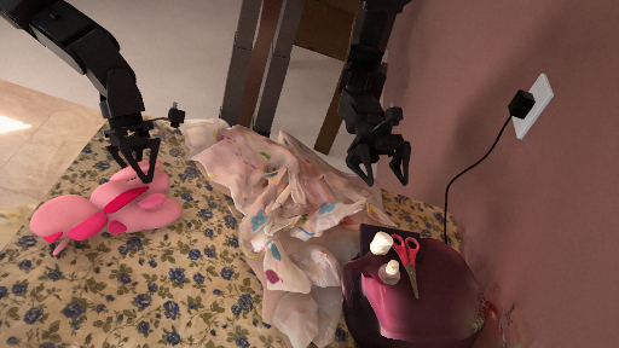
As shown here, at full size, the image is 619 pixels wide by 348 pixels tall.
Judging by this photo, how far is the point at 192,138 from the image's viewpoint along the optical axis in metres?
1.030

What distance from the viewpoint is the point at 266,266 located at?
805mm

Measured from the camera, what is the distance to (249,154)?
102.0 centimetres

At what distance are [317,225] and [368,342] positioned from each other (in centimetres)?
21.7

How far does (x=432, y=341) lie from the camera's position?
751mm

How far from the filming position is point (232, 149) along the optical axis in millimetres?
1022

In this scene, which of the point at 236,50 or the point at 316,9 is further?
the point at 316,9

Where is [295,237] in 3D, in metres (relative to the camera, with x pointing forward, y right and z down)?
(0.919, -0.026, 0.117)

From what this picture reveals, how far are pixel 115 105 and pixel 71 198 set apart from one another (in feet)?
0.559

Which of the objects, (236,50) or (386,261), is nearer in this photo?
(386,261)

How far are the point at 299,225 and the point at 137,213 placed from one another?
279 millimetres

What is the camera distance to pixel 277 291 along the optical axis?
32.89 inches

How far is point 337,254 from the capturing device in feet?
3.017

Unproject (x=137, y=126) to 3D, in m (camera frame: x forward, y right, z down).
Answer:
(0.835, -0.290, -0.080)

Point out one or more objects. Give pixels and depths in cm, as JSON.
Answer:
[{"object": "pink plush toy", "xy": [96, 212], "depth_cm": 83.1}, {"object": "small cream cylinder", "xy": [376, 248], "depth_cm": 82.9}, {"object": "dark rectangular slab", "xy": [370, 230], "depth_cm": 88.5}, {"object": "red handled scissors", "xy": [403, 253], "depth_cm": 84.7}]

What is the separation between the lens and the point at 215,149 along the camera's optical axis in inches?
39.99

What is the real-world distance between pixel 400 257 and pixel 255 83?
57.49 inches

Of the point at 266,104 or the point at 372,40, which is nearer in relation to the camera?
the point at 372,40
